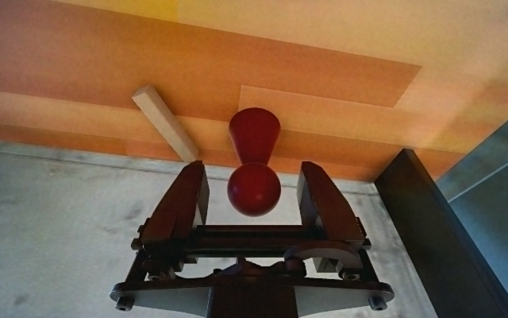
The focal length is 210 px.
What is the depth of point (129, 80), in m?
0.138
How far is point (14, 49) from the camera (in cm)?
12.5
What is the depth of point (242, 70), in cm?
13.2
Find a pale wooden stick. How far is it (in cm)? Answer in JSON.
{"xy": [182, 146], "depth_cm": 16.1}
